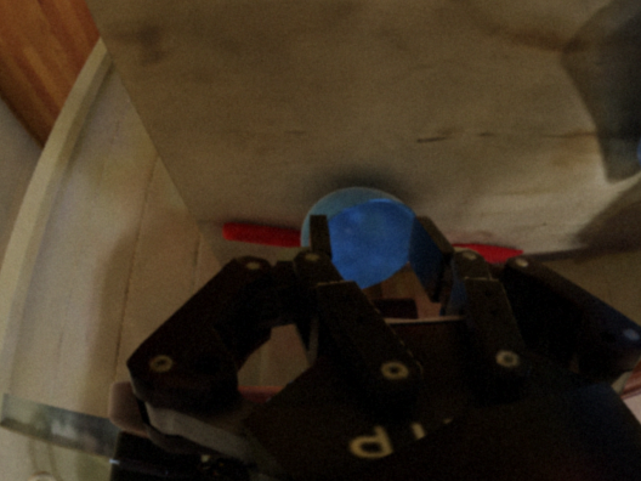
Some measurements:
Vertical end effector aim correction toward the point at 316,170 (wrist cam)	Up.
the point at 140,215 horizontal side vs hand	Left.
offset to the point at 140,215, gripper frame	9.2in left, then 4.5in down, then 11.8in forward.
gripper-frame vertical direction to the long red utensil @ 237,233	Down.
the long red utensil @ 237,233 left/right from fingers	2.8in left.
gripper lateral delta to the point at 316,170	0.8in left.
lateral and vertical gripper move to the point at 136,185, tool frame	9.8in left, then 3.3in down.
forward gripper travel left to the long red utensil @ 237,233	3.6in.
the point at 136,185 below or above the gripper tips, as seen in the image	Above.
